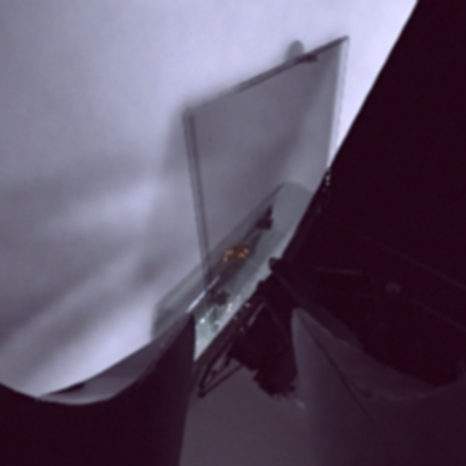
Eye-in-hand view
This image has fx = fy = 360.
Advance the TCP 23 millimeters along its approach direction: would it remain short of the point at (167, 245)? Yes
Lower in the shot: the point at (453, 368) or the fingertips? The point at (453, 368)
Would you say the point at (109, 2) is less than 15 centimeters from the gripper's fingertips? Yes
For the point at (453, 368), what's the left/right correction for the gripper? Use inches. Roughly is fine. 6 inches to the right
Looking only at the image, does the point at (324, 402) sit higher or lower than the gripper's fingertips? Lower
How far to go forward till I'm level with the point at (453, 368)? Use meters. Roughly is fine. 0.03 meters
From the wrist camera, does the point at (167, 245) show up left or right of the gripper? Left
